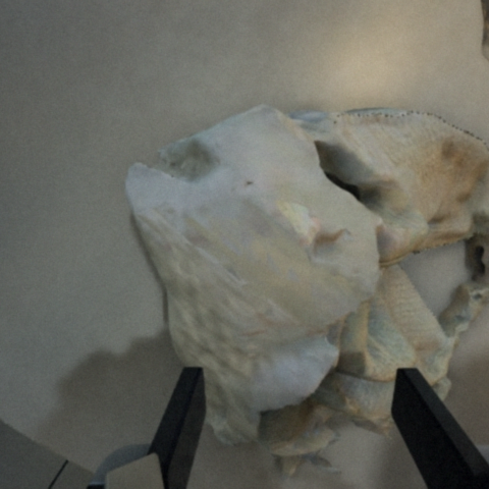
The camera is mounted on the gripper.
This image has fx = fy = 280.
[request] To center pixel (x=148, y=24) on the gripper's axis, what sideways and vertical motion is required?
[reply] Left: 7.5 centimeters, up: 15.4 centimeters
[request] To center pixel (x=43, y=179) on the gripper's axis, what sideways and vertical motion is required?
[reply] Left: 14.8 centimeters, up: 7.3 centimeters
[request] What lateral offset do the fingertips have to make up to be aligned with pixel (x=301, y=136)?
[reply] Right: 0.2 centimeters
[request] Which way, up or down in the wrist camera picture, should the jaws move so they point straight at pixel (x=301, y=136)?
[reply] Up
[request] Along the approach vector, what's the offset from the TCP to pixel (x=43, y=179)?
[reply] Approximately 8.2 centimeters
